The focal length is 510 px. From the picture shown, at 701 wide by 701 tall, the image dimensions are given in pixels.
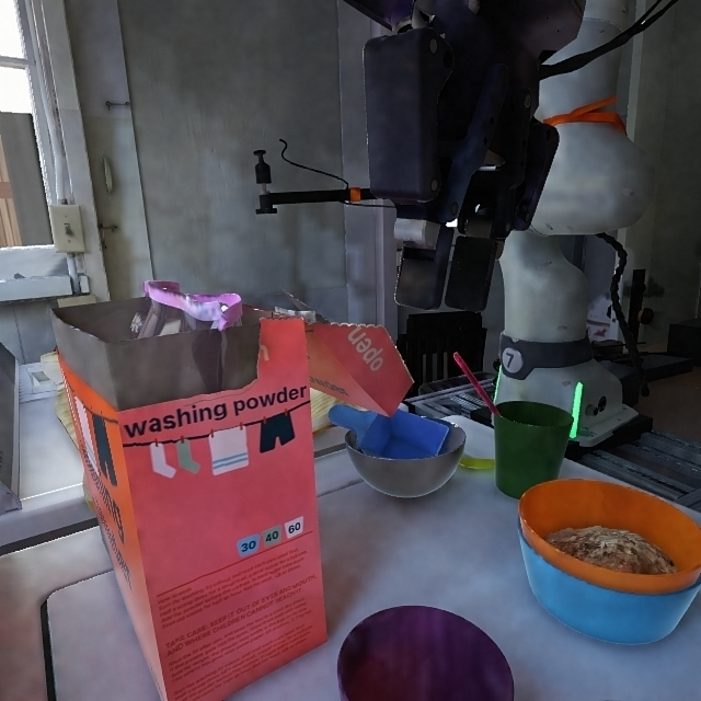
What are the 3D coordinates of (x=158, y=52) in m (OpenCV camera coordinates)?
(-0.503, -0.780, 1.325)

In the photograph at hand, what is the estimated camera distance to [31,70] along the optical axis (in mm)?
1176

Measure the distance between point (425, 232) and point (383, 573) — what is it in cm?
29.3

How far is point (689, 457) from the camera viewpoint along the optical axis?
2.263ft

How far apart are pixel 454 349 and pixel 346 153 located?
2.690ft

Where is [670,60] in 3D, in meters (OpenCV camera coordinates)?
(0.957, -0.865, 1.513)

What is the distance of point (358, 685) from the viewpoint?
24.6 cm

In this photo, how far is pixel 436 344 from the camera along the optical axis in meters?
1.991

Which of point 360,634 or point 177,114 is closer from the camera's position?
point 360,634

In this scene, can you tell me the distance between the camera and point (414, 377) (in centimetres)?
183.7

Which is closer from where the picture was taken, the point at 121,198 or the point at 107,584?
the point at 107,584

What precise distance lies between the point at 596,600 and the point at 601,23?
63.8 cm

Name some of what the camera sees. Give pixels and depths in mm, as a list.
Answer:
- steel bowl [448,459]: 470 mm
- green cup [535,424]: 539 mm
- blue bowl [640,618]: 310 mm
- orange detergent box [148,440]: 248 mm
- zip bag [164,310]: 288 mm

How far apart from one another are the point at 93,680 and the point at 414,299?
308mm

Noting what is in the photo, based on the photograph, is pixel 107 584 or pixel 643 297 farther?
pixel 643 297

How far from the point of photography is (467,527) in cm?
45.7

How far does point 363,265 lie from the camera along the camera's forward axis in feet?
5.901

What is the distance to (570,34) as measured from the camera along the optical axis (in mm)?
219
